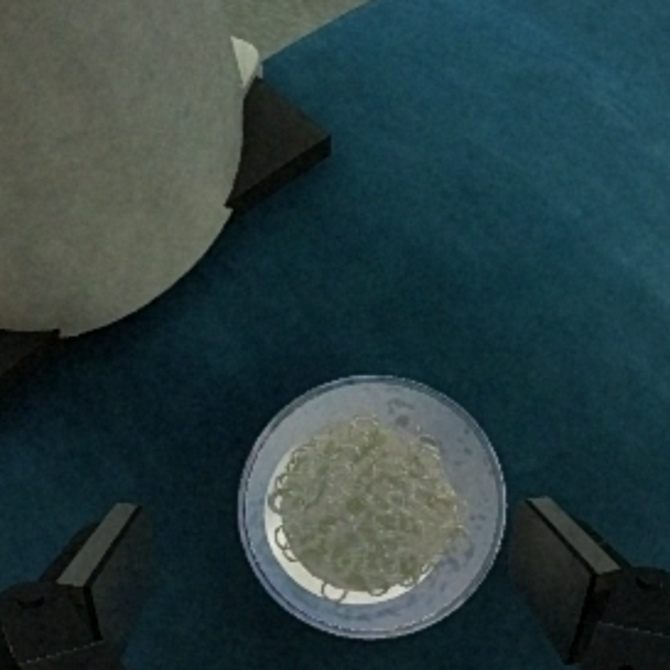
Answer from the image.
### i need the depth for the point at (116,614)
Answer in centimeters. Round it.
9cm

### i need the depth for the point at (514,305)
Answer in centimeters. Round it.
18cm

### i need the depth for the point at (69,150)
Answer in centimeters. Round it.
11cm

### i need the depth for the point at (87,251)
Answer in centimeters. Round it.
14cm

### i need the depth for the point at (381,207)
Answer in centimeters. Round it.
19cm

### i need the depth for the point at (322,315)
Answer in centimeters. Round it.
18cm

